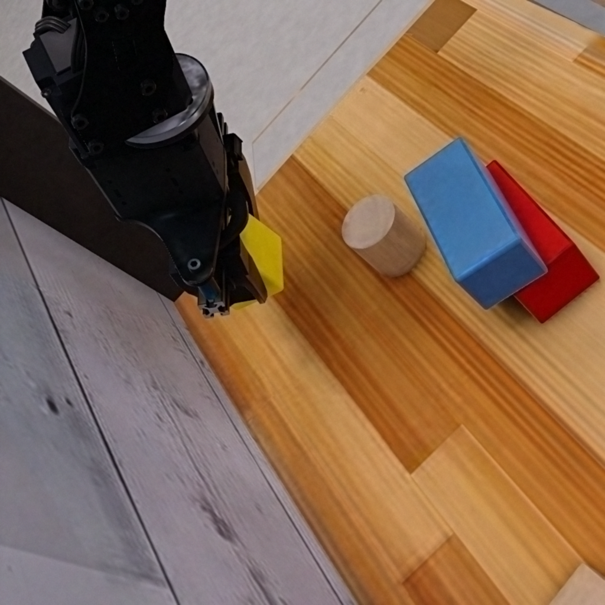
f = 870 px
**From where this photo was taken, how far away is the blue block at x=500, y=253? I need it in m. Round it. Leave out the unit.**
0.31

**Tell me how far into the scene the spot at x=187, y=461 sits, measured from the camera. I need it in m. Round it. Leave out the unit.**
0.33

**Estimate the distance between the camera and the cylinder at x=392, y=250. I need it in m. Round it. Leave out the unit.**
0.39

